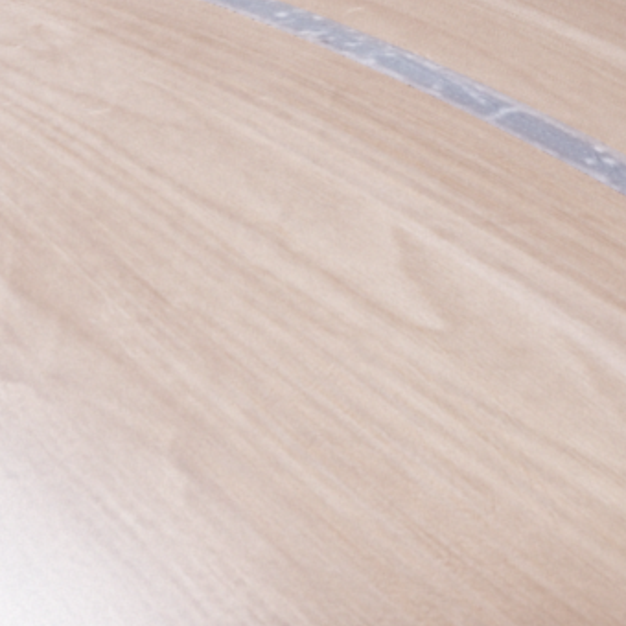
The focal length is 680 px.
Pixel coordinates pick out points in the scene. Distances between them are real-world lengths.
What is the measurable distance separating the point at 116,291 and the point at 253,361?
1.74 inches

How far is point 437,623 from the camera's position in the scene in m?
0.12

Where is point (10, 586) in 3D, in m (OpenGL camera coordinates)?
(-0.063, -0.057, -0.123)

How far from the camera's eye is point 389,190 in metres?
0.20

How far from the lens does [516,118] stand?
23.4 cm

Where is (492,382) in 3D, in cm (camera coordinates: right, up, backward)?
(4.3, -1.7, -15.9)

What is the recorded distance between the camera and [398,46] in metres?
0.27

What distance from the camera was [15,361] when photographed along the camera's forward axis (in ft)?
0.53

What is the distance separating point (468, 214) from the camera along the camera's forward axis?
19.8 cm

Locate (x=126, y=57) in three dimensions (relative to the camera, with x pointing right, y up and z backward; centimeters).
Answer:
(-7.7, 10.7, -26.1)

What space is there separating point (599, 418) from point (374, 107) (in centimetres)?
13.7

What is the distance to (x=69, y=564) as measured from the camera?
127mm

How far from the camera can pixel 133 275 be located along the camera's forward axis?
0.590 ft

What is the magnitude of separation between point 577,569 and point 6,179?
204mm

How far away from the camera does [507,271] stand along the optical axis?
0.18m
